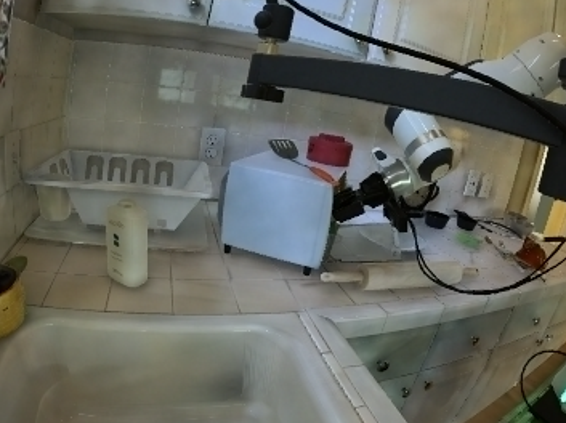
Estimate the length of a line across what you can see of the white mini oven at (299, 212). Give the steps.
Actual size ≈ 43.5 cm
Opposite edges: (220, 190), (399, 240)
Apparent size = sqrt((399 - 220)^2 + (240 - 190)^2) = 186 px
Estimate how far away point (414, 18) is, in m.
0.80
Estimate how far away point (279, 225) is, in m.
0.70
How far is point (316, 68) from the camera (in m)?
0.23
